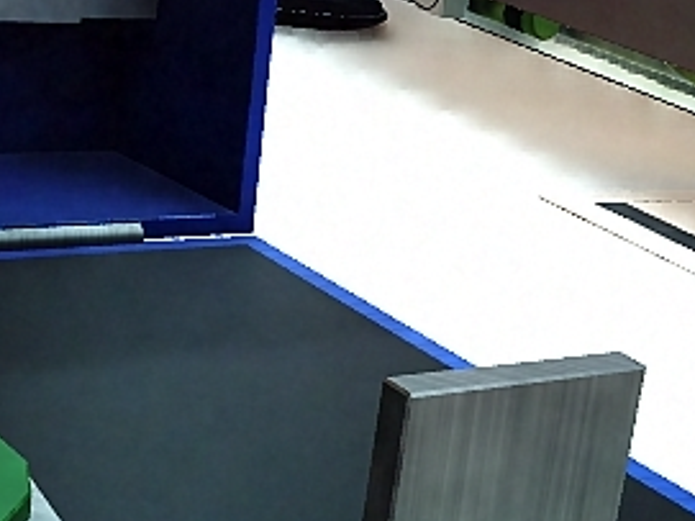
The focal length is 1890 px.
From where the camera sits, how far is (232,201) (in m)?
0.35

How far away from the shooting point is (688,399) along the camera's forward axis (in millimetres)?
436

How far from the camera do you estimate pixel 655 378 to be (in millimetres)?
447

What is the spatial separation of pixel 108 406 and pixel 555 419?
0.378 feet

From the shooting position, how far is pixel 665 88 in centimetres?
80.9

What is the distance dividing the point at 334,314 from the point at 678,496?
3.03 inches

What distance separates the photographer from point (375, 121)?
67.0 centimetres

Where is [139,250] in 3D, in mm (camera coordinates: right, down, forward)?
(-36, -2, 334)

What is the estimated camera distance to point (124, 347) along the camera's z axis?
0.29 meters

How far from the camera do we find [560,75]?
803mm

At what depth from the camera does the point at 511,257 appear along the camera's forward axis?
529mm

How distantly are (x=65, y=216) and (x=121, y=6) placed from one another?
5.2 cm

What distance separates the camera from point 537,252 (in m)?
0.54

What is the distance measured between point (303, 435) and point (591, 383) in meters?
0.11

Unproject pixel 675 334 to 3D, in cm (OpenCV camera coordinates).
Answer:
(8.4, 1.9, 48.1)

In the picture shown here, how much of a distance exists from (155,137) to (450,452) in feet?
0.75

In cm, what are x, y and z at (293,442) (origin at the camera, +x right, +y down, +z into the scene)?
(-0.7, 2.5, 25.9)
